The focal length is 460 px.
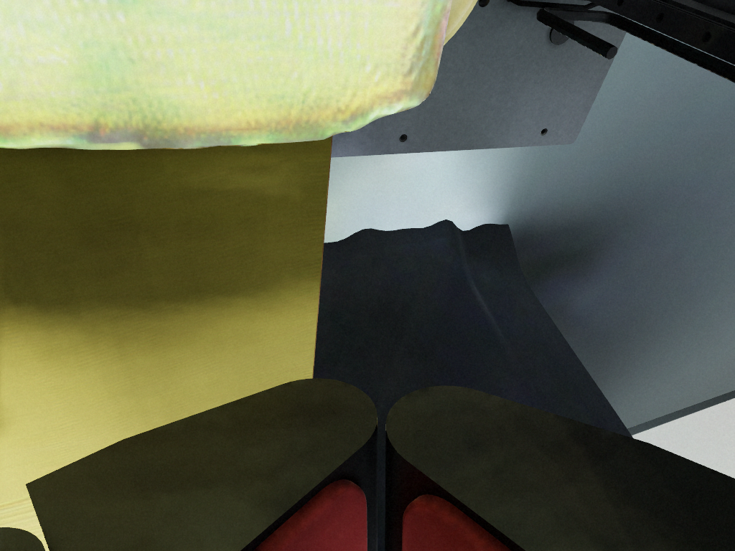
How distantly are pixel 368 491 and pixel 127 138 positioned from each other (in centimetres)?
7.9

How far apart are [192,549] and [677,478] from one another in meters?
0.072

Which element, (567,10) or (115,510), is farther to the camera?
(567,10)

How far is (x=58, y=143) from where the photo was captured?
0.083 m

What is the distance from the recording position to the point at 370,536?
90 millimetres

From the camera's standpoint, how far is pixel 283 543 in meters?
0.064

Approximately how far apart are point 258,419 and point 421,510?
1.31 inches

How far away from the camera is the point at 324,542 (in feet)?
0.237

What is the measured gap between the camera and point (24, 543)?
0.061 metres

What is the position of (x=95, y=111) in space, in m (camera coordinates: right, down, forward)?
(-0.047, -0.029, 0.081)

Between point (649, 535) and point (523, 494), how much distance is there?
0.65 inches

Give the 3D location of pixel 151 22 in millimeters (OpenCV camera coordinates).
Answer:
(-34, -40, 73)

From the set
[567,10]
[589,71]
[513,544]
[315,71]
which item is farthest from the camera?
[589,71]

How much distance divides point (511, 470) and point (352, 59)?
78 millimetres

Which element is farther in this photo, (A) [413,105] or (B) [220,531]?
(A) [413,105]

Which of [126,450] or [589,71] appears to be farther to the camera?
[589,71]

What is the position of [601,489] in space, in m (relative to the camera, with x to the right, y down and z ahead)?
(0.035, 0.032, 0.070)

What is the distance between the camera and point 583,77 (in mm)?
555

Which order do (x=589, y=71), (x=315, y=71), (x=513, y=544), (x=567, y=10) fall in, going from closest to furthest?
(x=513, y=544)
(x=315, y=71)
(x=567, y=10)
(x=589, y=71)

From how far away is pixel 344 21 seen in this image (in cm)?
8.2

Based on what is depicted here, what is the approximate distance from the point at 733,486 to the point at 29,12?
12.7 centimetres

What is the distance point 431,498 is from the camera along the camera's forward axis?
0.237 ft

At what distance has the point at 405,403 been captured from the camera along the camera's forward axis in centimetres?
9.0
